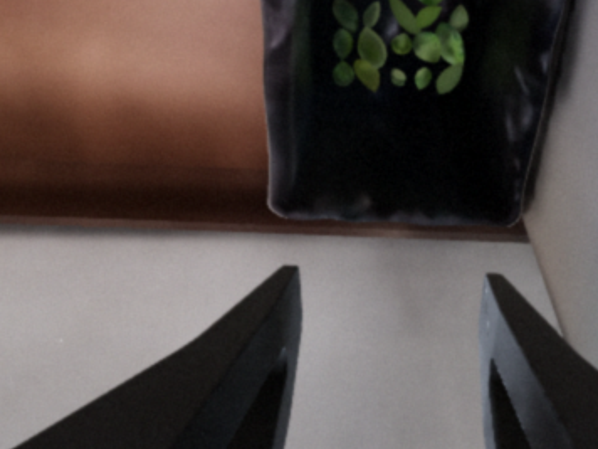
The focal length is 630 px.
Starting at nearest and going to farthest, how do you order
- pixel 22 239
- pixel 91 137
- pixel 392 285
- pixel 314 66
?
pixel 314 66 < pixel 392 285 < pixel 22 239 < pixel 91 137

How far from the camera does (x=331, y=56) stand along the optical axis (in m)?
0.577

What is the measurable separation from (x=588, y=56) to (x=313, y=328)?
406mm

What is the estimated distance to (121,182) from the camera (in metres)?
0.868

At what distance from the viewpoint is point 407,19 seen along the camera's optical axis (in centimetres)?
54.5

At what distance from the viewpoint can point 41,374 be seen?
645 millimetres

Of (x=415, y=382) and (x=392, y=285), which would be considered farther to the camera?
(x=392, y=285)

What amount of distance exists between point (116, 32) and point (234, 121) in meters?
0.179

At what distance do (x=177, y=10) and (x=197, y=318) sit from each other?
363 millimetres

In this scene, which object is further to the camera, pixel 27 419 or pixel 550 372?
pixel 27 419

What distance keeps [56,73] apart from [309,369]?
19.68 inches

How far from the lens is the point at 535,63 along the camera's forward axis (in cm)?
41.8

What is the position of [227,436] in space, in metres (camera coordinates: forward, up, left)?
(0.077, -0.024, 0.008)

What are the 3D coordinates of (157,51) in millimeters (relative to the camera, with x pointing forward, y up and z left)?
(795, 217, 175)

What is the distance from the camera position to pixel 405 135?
584 mm

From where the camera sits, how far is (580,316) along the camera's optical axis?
38.9 cm

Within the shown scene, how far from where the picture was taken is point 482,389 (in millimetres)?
108
